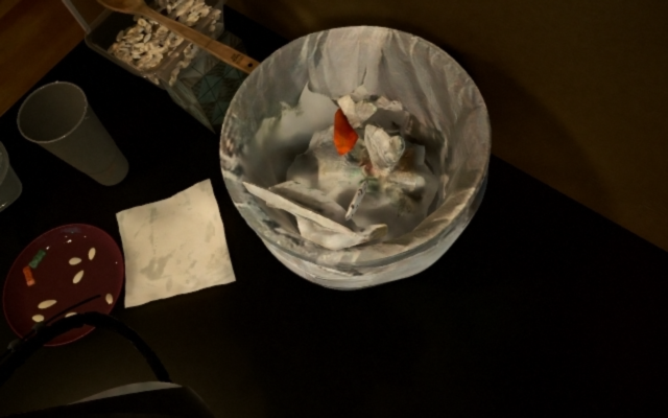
> I'd like to know the distance between the tall frosted cup located at x=85, y=145 and the white paper napkin located at x=164, y=235. Measure in centimetres. Number only.
17.5
> I'd like to know the distance between the spot at x=349, y=309 and the wooden spoon located at x=241, y=62. Measure in centimetres. Number only.
36.6
> I'd like to know the distance between the spot at x=660, y=133 and the spot at x=595, y=355. Measure in centimetres. Number only.
29.8
> I'd like to know the distance between the spot at x=626, y=3 and the spot at x=523, y=249. Measure in centimetres. Number only.
37.2
> I'd like to know the distance between the spot at x=558, y=91 and the spot at x=368, y=109. Measure in centimetres. Number only.
22.5
> What's the camera depth reading for the white paper napkin located at x=164, y=235, in centimetres? Number only.
84.1
